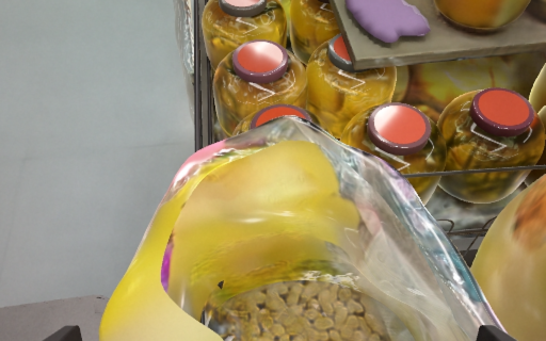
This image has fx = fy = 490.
Measure the sideways offset of pixel (442, 257) from the jaws.
a) 91 mm to the right
b) 91 mm to the left
-> a)
From the jaws, how far left or right is pixel (211, 293)?
a) 64 mm to the right
b) 64 mm to the left
-> b)
Is pixel (369, 229) to your left, gripper-wise?
a) No
b) Yes
-> a)
